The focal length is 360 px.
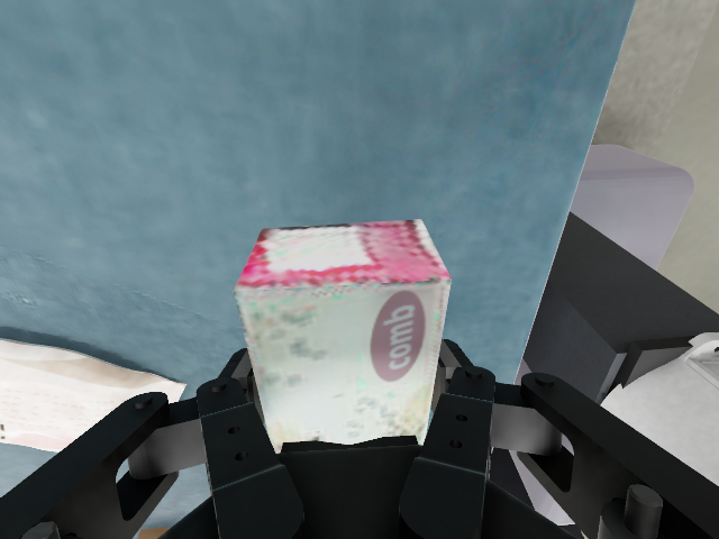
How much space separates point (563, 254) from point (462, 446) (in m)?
0.501

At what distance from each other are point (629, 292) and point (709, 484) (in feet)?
1.416

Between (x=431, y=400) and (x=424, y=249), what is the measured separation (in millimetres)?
56

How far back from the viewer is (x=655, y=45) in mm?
887

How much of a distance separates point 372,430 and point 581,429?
0.072m

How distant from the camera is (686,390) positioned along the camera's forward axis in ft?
1.038

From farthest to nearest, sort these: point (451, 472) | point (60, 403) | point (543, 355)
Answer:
point (543, 355) > point (60, 403) > point (451, 472)

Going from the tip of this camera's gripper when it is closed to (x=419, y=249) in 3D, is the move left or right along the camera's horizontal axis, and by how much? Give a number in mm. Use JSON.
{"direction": "right", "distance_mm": 24}

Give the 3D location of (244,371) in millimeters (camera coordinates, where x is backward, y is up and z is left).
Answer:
(-117, -33, 37)

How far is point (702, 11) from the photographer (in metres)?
0.857

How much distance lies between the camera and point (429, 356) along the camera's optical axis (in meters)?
0.114

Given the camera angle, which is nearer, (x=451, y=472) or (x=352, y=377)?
(x=451, y=472)

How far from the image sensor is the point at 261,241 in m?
0.123

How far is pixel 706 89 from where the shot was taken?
951 mm

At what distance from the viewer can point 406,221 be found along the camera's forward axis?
0.132m

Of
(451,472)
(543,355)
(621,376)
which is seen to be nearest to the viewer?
(451,472)

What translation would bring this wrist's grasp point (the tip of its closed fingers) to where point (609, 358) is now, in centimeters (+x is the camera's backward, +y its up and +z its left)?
(-20.1, -5.1, -24.7)

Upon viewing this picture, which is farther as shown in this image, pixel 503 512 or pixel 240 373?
pixel 240 373

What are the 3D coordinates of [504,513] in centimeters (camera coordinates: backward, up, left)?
(-6.3, -4.2, -2.5)

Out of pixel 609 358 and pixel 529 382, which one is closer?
pixel 529 382

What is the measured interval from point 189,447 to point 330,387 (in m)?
0.043

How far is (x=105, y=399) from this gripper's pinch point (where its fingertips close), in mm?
240

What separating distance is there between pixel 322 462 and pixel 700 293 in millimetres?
1777

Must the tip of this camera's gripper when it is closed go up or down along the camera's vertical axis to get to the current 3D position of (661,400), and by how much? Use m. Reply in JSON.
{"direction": "down", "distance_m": 0.082}

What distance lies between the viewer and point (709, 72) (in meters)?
0.930

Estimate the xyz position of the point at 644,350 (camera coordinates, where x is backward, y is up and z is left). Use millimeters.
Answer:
(-324, -72, -253)

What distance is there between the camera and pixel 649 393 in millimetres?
334
